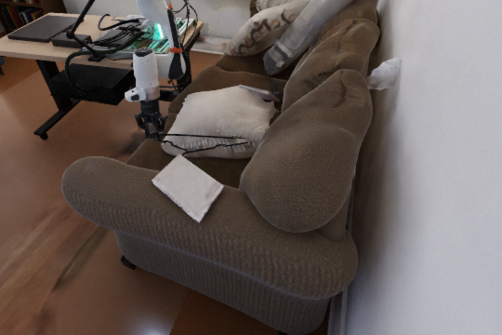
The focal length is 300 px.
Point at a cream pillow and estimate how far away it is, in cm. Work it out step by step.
Location: (263, 37)
Edge pixels: (253, 15), (278, 37)
Size in pixels = sqrt((278 - 253)^2 + (37 - 15)^2) = 33 px
Actual size: about 21.2 cm
Distance from the camera = focal length * actual size / size in pixels = 300 * 21.2 / 33 = 192.7 cm
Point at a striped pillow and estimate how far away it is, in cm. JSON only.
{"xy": [275, 56], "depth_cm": 179.5}
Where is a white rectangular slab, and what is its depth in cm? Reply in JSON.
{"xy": [179, 189], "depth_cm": 85.3}
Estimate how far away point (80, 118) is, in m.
2.450
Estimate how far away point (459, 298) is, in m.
0.423
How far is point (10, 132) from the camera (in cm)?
236.5
